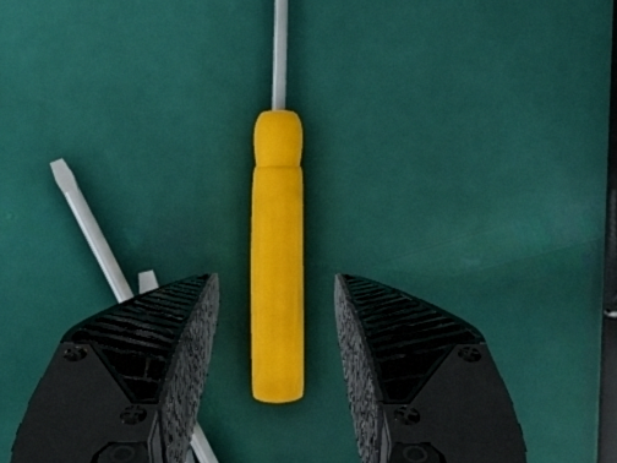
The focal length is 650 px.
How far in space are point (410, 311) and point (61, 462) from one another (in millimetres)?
82

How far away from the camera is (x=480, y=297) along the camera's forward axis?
0.809ft

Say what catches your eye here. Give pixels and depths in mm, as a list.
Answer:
- yellow handled screwdriver (279, 162): 224 mm

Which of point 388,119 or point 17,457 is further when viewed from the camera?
point 388,119

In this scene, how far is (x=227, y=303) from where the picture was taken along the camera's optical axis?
24.3cm

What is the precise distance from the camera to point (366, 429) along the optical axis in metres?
0.133

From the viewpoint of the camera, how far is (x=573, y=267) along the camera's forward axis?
0.247m

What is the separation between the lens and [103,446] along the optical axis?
0.108 m

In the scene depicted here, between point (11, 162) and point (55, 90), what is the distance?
0.031 m

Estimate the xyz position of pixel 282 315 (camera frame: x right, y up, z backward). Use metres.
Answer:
(-0.009, -0.029, -0.226)

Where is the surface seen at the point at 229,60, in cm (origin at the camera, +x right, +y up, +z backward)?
(-2.9, 6.3, -23.8)

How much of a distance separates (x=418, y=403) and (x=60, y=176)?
161 millimetres

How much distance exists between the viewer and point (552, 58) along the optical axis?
0.794 feet

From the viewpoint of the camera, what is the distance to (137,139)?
0.781 ft

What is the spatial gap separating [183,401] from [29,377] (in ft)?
0.435

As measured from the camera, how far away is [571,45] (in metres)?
0.242

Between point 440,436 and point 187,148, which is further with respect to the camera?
point 187,148
